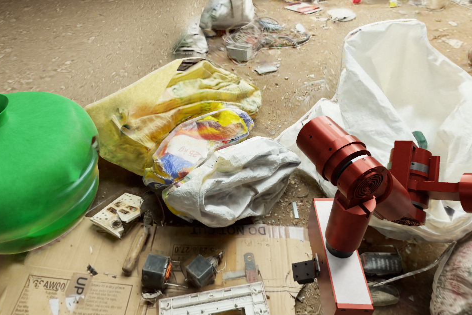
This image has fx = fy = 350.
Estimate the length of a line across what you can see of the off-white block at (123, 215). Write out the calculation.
Physical size ≈ 9.1 cm
Opposite edges: (109, 204), (133, 223)
Size in the image = √((133 − 109)² + (223 − 204)²) = 31 px
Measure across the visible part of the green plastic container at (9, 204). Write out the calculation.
Physical size ≈ 40.5 cm
Opposite edges: (0, 93), (0, 254)
Size in the image = 254 − 93 = 161 px
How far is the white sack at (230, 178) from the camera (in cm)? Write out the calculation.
Physical size ≈ 20.1 cm
Opposite edges: (212, 154), (258, 216)
Size in the image = √((258 − 212)² + (216 − 154)²) = 77 px
Depth = focal length × physical size ÷ size in the image = 350 × 20.1 ÷ 77 = 91.4 cm
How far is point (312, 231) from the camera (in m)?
0.532
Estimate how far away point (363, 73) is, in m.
1.038
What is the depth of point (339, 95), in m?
1.044
